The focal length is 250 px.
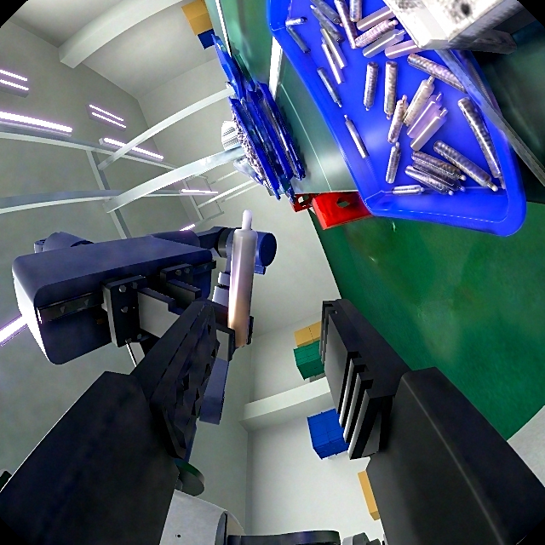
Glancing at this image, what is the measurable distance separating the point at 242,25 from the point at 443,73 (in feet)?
2.31

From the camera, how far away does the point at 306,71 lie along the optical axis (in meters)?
0.28

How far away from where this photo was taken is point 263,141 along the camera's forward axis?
2.266 ft

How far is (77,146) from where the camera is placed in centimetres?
113.4

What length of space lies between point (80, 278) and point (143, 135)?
1.68 meters

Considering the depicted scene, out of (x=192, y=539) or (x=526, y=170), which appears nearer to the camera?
(x=526, y=170)

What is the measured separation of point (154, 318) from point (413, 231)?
1922 millimetres

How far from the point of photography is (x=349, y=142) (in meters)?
0.31

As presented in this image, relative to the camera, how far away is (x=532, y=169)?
0.07m

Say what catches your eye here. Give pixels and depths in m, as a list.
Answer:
- metallic cylinder (243, 296): 0.113 m
- mottled grey cylinder (370, 102): 0.211 m

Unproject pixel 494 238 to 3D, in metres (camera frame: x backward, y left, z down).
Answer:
(-0.850, -1.036, -0.161)

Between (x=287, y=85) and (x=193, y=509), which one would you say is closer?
(x=193, y=509)

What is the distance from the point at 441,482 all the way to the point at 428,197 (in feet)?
0.83

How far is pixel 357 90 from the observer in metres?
0.23

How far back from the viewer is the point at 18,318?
51.9 cm

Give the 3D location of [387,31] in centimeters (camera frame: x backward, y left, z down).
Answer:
(-11.6, -8.9, -18.7)

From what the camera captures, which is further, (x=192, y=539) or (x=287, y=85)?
(x=287, y=85)

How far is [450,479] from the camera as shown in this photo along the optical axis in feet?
0.04
